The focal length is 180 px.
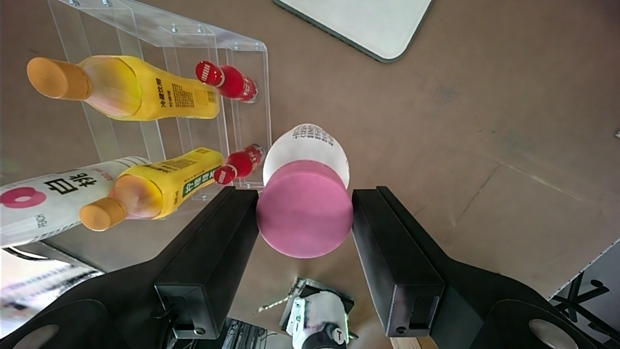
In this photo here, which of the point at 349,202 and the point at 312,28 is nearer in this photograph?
the point at 349,202

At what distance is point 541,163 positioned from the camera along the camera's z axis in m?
0.47

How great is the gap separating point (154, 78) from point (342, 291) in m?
0.68

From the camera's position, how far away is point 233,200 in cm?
7.1

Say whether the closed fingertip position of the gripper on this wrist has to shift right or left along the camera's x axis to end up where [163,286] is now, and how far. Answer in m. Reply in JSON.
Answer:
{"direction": "left", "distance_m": 0.029}

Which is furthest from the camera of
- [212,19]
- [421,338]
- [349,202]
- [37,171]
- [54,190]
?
[37,171]

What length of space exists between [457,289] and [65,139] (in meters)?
0.76

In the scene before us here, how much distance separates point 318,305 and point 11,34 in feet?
3.11

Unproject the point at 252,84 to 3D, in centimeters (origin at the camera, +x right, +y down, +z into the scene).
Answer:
(-11.1, -17.4, 35.7)

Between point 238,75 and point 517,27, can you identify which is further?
point 517,27

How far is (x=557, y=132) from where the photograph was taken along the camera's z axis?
17.73 inches

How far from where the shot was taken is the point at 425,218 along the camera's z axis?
519 millimetres

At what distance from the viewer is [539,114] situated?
437mm

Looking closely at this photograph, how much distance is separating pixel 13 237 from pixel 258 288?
1.769ft

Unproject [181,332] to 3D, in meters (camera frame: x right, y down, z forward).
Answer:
(-0.031, 0.038, 0.045)

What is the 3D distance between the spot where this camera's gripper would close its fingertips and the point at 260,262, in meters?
0.56

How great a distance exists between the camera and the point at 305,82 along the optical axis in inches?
16.28

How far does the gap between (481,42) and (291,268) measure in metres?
0.73

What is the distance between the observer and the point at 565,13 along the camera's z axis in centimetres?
37.8

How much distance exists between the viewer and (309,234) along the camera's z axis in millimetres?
73

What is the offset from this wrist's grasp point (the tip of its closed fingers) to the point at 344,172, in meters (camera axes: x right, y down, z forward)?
(0.022, -0.015, 0.018)

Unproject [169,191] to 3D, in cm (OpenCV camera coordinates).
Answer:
(-17.3, 2.0, 22.7)

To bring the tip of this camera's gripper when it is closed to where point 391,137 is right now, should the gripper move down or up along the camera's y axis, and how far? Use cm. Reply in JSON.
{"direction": "up", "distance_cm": 10.4}

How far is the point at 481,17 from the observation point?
0.38 m

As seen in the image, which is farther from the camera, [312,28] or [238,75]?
[312,28]

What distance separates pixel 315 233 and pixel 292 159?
1.45 inches

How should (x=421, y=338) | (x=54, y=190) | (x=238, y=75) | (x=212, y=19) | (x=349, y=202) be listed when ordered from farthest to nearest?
(x=421, y=338) > (x=212, y=19) > (x=238, y=75) > (x=54, y=190) > (x=349, y=202)
